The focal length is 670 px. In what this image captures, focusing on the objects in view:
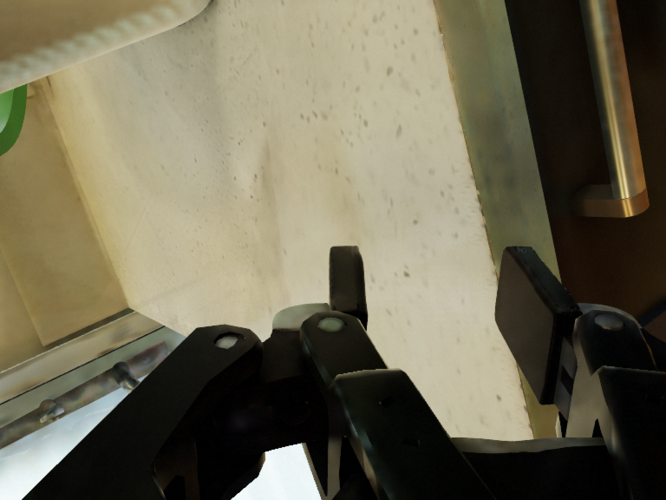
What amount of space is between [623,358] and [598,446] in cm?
2.1

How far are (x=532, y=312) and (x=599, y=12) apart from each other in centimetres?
17.2

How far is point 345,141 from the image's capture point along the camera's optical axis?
0.310 metres

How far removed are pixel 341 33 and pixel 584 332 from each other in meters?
0.196

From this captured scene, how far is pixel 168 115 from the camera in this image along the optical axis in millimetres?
473

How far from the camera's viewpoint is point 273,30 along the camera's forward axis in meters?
0.323

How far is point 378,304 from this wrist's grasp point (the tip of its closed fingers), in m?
0.172

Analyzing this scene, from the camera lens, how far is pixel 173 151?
49.2 centimetres

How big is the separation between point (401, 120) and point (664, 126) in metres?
0.163

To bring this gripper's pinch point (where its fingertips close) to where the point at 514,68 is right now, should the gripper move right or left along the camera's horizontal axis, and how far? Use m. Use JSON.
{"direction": "right", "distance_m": 0.046}

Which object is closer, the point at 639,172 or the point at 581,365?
the point at 581,365

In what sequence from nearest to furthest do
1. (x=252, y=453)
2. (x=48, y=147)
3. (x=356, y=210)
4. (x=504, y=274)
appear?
(x=252, y=453)
(x=504, y=274)
(x=356, y=210)
(x=48, y=147)

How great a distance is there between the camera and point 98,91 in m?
0.584

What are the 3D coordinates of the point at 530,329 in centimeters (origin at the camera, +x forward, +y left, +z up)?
(14.6, -4.3, -1.7)

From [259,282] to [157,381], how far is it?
35.2cm

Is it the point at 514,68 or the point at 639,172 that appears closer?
the point at 514,68

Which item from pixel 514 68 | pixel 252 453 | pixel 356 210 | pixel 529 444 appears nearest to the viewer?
pixel 529 444

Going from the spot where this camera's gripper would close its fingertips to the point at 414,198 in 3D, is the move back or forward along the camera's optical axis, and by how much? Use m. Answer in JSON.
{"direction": "forward", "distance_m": 0.114}

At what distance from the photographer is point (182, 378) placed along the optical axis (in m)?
0.106

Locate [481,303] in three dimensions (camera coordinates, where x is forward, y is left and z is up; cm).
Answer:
(27.5, -6.1, -2.2)

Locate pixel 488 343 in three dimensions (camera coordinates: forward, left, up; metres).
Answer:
(0.282, -0.065, -0.039)

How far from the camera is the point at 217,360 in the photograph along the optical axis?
0.111m

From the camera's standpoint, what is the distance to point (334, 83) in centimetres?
30.0

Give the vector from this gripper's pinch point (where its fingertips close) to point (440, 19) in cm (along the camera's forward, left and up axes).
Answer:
(6.5, -1.4, 8.8)

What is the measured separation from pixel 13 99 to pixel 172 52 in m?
0.100

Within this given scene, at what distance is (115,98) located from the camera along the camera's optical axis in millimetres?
553

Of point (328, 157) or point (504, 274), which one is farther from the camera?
point (328, 157)
